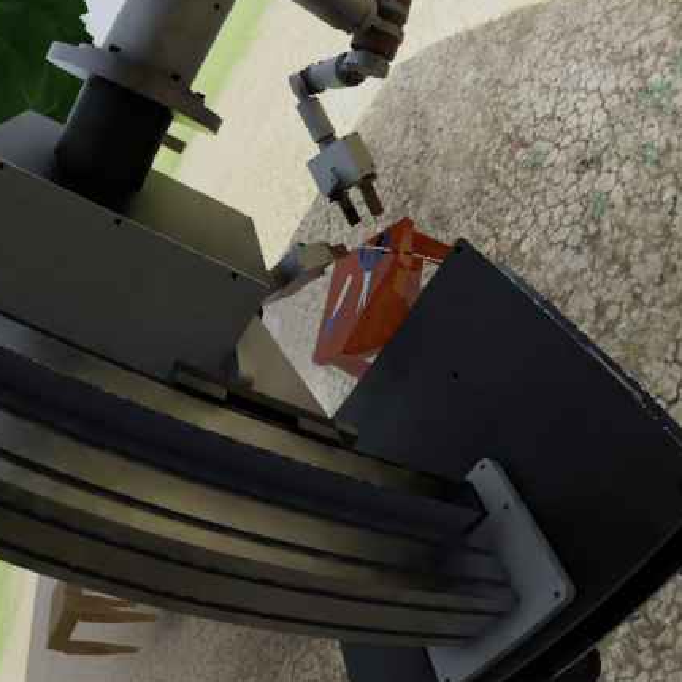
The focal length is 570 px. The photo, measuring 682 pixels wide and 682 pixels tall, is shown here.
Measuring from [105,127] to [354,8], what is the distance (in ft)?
1.308

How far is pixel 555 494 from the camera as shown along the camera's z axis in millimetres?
507

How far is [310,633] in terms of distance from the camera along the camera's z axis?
413 millimetres

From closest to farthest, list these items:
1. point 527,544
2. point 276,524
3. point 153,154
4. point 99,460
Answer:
point 99,460
point 276,524
point 153,154
point 527,544

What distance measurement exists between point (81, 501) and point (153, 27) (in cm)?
36.8

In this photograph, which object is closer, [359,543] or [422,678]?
[359,543]

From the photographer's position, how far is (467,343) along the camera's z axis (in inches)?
27.79

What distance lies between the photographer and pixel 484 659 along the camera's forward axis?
0.471 m

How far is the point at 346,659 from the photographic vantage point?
64.6cm

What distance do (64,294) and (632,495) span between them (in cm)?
50.7

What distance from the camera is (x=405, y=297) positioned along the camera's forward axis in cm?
105.0

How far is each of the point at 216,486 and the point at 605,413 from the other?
35.0 centimetres

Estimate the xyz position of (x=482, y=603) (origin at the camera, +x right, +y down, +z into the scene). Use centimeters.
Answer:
(12.5, 22.8, 45.0)

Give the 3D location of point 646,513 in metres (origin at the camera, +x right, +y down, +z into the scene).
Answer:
(0.255, 0.149, 0.417)

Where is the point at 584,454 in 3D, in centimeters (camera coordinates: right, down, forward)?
(22.8, 11.0, 49.6)

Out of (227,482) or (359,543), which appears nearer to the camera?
(227,482)

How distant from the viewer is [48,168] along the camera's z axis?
0.397 m

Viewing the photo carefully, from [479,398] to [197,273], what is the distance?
366mm

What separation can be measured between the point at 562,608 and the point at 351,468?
232mm

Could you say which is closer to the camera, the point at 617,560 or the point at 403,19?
the point at 617,560

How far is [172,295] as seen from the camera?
0.450 m

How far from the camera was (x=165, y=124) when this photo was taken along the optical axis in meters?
0.454

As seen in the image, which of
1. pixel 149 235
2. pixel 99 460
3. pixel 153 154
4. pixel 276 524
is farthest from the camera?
pixel 153 154
